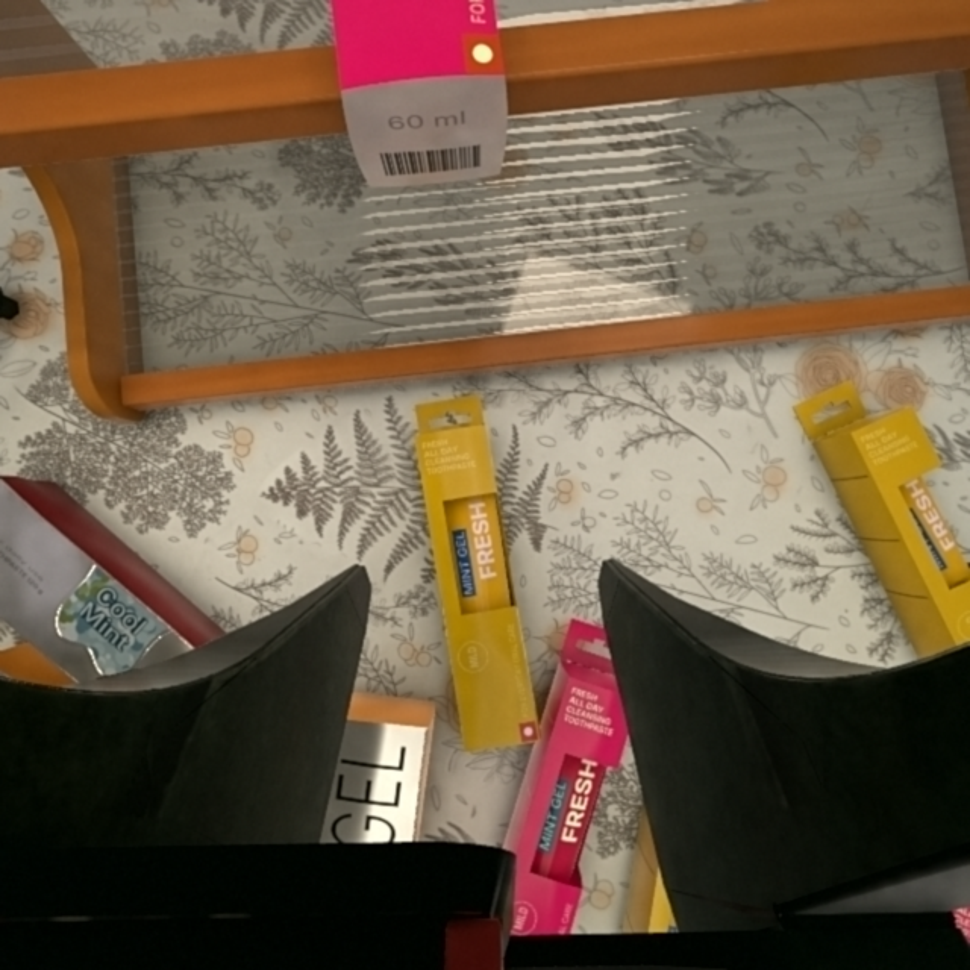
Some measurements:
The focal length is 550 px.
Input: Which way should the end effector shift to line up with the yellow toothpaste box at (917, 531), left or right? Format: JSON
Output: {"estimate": "right"}
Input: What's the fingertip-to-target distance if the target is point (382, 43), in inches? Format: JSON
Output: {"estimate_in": 4.6}
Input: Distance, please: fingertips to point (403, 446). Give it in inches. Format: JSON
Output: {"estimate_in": 6.8}
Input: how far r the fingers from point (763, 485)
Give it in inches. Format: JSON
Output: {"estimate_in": 8.8}
